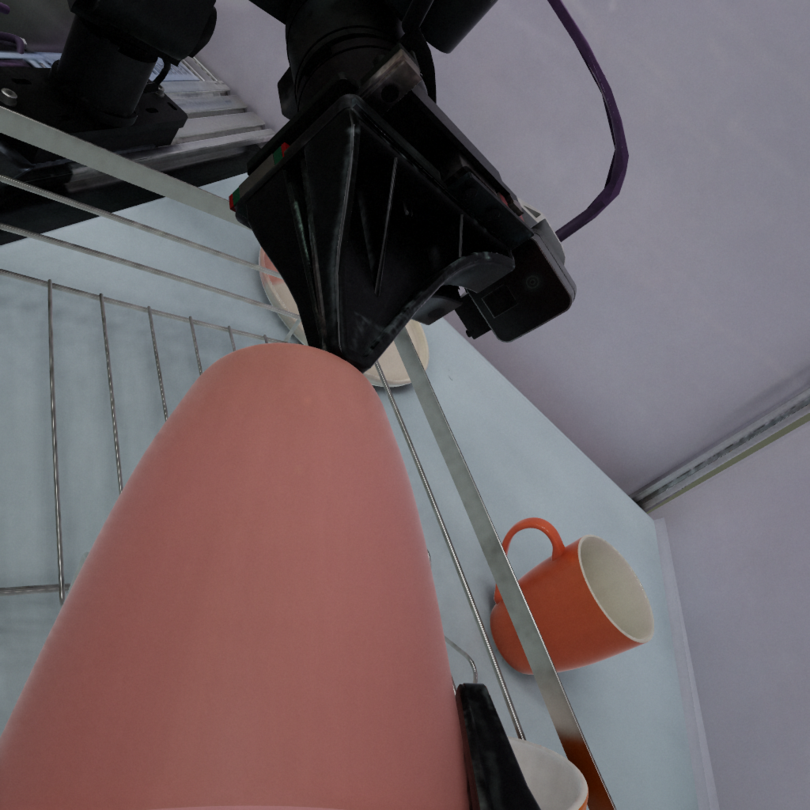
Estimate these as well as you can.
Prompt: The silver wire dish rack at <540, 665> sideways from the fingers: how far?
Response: 2.5 inches right.

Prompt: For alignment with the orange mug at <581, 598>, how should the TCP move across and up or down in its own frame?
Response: 4.5 inches right, 5.3 inches down.

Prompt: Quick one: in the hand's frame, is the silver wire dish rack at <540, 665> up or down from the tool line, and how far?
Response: 4.6 inches down.

